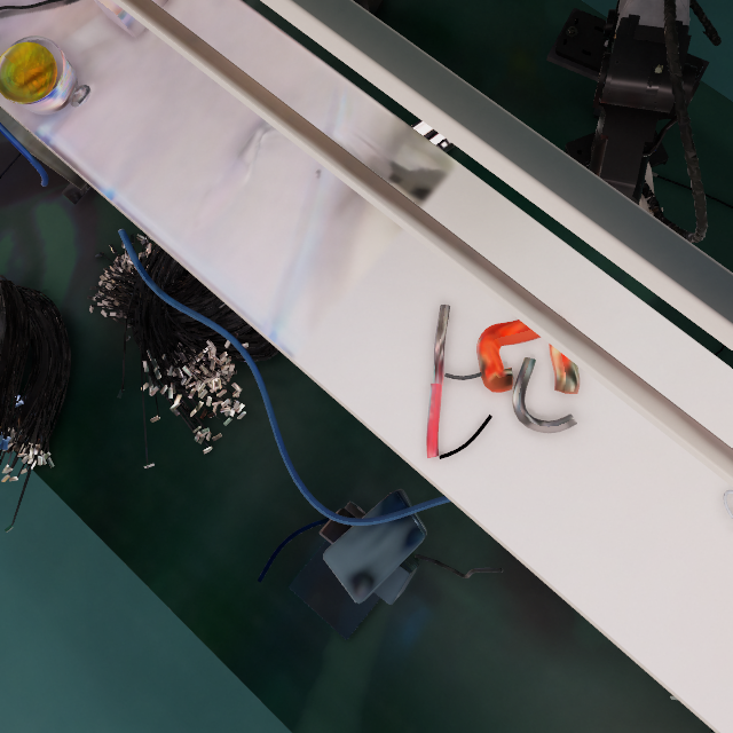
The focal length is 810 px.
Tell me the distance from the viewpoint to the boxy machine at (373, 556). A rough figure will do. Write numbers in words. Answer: One hundred five centimetres.
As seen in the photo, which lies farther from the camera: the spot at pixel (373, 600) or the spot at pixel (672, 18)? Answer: The spot at pixel (373, 600).
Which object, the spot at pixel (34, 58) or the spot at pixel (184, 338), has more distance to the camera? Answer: The spot at pixel (184, 338).
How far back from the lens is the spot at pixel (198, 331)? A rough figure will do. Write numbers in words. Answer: One hundred twenty-three centimetres.
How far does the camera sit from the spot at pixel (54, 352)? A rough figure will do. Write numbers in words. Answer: One hundred thirty-six centimetres.
